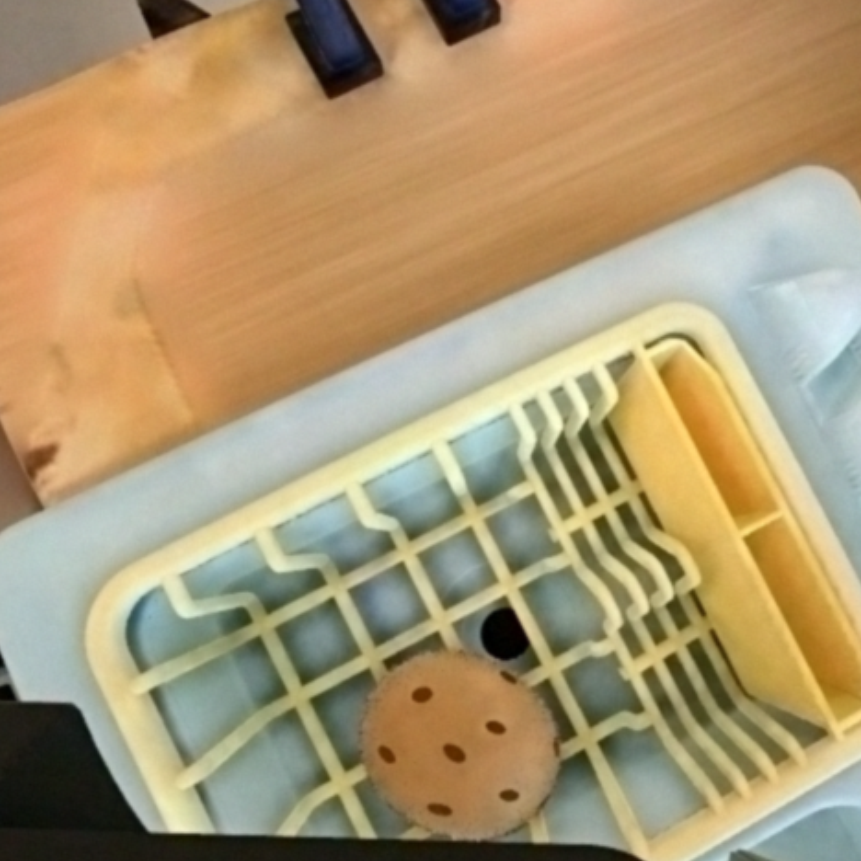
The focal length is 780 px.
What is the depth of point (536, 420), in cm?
24.1
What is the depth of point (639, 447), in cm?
23.3
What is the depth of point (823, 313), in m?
0.20
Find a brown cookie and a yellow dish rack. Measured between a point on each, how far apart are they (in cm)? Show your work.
Brown cookie: pixel (447, 718), depth ≈ 21.4 cm
Yellow dish rack: pixel (674, 435), depth ≈ 20.9 cm
Difference in the image plane ≈ 10.0 cm
Depth difference = 21.4 - 20.9 = 0.5 cm
Distance = sqrt(difference in the image plane^2 + depth difference^2) = sqrt(10.0^2 + 0.5^2) = 10.0 cm
